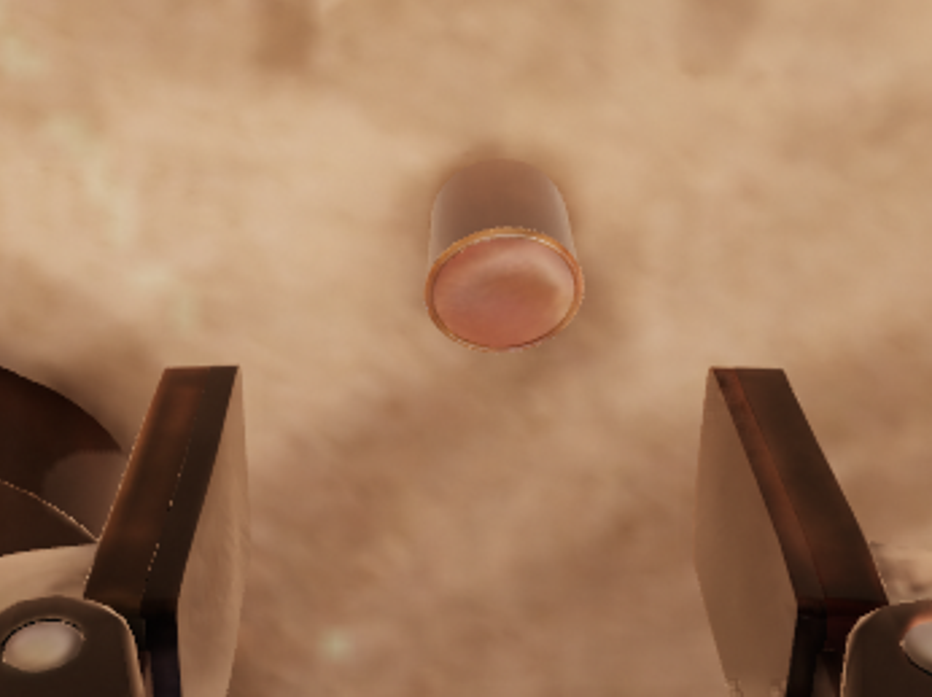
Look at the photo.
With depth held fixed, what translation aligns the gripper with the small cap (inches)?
right by 0.3, up by 0.1
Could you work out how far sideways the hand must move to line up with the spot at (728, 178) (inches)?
right by 1.4
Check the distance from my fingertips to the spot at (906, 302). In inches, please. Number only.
3.7
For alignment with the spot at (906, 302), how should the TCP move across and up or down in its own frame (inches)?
right by 2.5, down by 0.6
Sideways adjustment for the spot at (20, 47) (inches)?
left by 2.2
